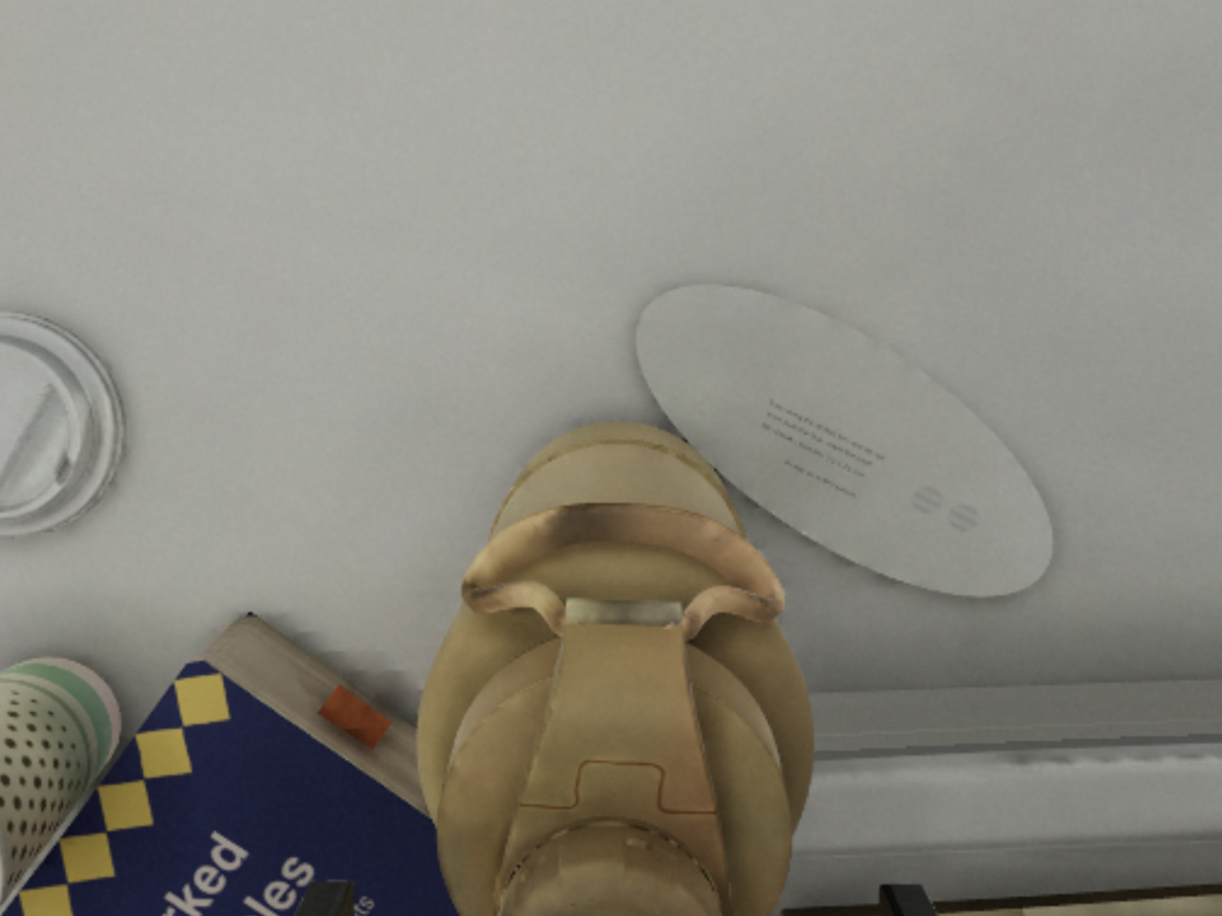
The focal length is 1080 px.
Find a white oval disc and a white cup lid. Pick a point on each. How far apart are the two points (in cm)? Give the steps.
White oval disc: pixel (824, 448), depth ≈ 43.0 cm
White cup lid: pixel (10, 382), depth ≈ 41.1 cm
Gap in the image plane ≈ 31.6 cm
Depth gap = 43.0 - 41.1 = 1.9 cm
Distance = √(gap in the image plane² + depth gap²) = √(31.6² + 1.9²) = 31.7 cm
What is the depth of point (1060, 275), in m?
0.426
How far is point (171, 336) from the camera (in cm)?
42.7
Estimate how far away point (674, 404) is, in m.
0.425
